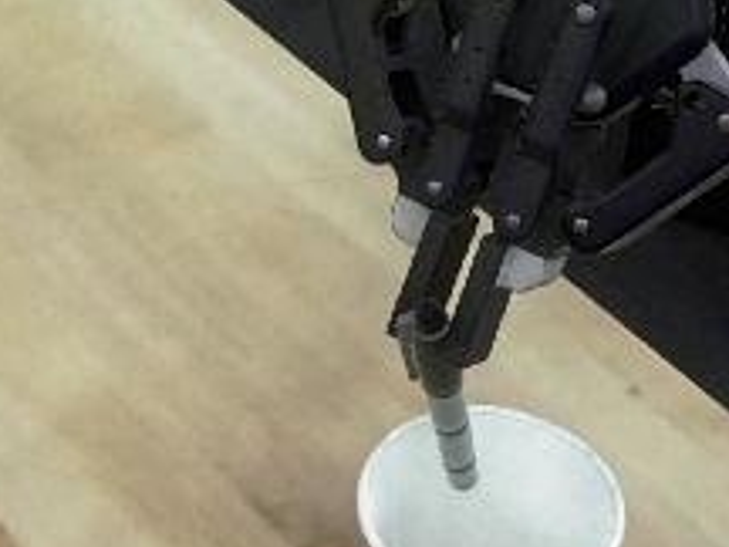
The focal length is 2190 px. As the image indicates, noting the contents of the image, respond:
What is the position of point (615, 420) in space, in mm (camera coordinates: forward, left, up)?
(903, -103, -60)

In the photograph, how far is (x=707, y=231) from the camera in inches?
93.00

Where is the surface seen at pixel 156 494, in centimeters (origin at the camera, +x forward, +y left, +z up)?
(85.3, 8.1, -8.6)

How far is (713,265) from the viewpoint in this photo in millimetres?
2322

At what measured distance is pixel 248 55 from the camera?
107.1 cm

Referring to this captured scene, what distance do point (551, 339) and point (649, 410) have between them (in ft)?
0.18

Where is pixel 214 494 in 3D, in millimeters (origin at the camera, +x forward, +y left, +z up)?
(856, 59, -87)

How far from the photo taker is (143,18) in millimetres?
1088

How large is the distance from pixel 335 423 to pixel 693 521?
14.8 centimetres

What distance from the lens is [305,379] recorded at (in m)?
0.91

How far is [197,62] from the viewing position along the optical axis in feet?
3.49

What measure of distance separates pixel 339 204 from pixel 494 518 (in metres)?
0.25

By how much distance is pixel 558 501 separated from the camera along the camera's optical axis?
758mm

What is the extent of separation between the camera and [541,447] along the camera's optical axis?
2.466ft

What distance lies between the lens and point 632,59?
0.57 metres
